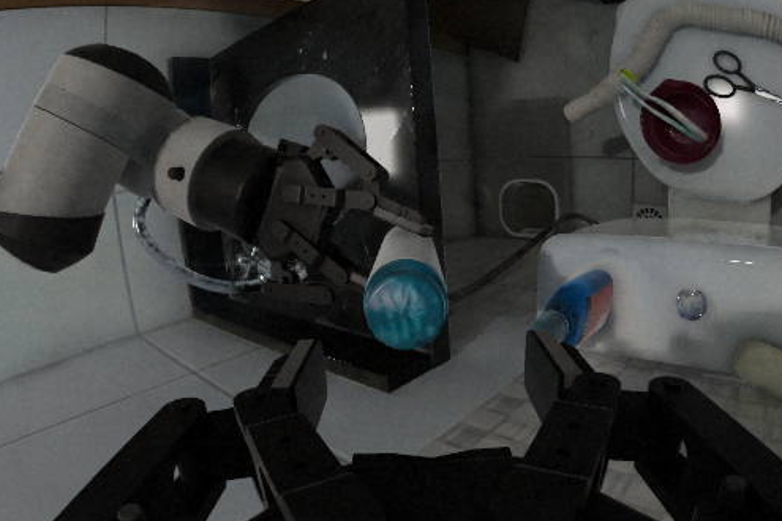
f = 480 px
The gripper-frame vertical offset from the gripper line to point (487, 419) comes out to 173 mm down.
The sideways and vertical offset from the gripper's axis to point (111, 78) is 216 mm to the left and 139 mm up.
The fingertips would draw level with the blue mouthwash bottle at pixel (594, 284) after a forward move of 314 mm.
From the hand's current position, the blue mouthwash bottle at pixel (594, 284) is to the right.
Lining my fingers up with point (646, 277) takes a sideways move of 259 mm to the right.
Point (487, 419) is positioned to the gripper's right.
